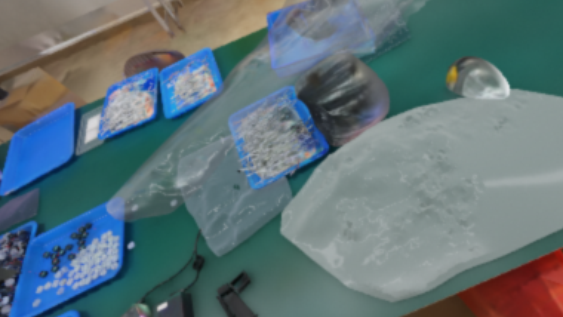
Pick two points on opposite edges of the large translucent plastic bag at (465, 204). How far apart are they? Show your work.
Physical size ≈ 41.7 cm
Edge pixels: (420, 106), (491, 260)
Size in pixels = √((491 − 420)² + (260 − 106)²) = 170 px
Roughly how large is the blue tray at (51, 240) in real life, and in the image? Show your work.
Physical size ≈ 33.0 cm
Edge pixels: (19, 284), (124, 232)
Size in pixels = √((124 − 19)² + (284 − 232)²) = 117 px
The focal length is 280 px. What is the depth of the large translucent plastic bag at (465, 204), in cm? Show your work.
Depth = focal length × physical size ÷ size in pixels = 280 × 41.7 ÷ 170 = 68.7 cm
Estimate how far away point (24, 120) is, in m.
1.423
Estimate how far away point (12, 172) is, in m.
1.163
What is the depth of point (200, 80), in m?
1.178
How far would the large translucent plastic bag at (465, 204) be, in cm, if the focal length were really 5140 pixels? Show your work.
Depth = focal length × physical size ÷ size in pixels = 5140 × 41.7 ÷ 170 = 1260.8 cm
